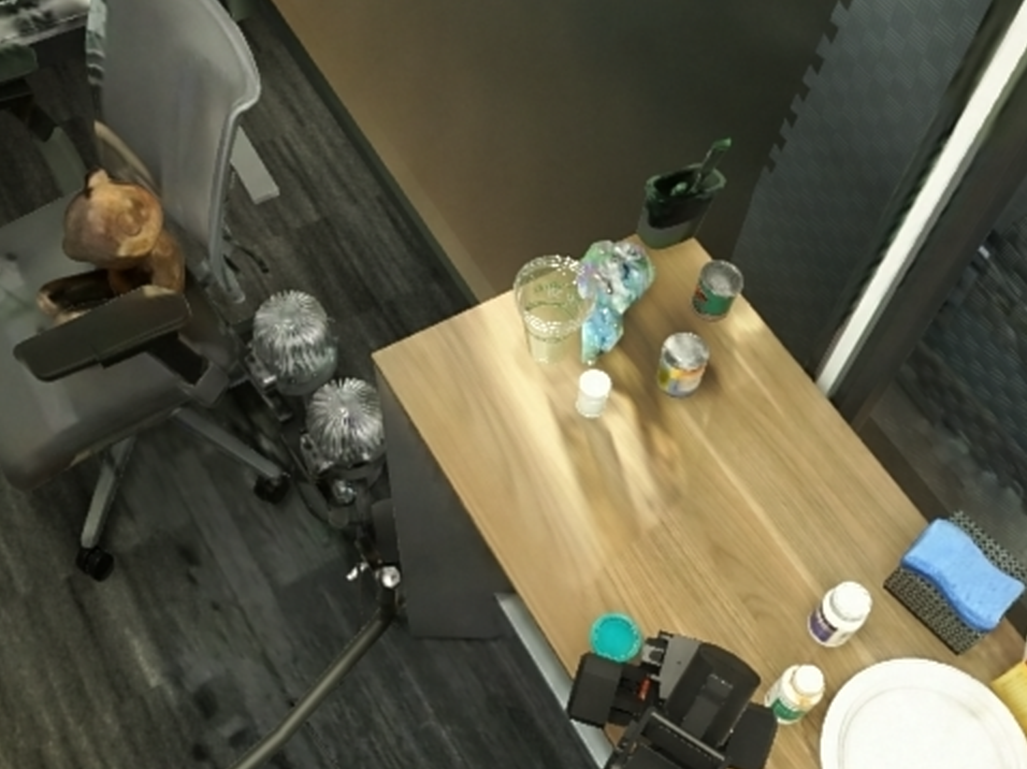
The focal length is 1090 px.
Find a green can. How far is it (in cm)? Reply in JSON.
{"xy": [712, 278], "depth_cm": 132.9}
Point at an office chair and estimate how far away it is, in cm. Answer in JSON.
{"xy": [175, 59], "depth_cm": 175.0}
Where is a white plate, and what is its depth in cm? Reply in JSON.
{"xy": [892, 767], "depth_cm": 111.5}
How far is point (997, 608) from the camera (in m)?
1.112
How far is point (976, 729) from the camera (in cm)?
114.0
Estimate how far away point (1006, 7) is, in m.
0.877
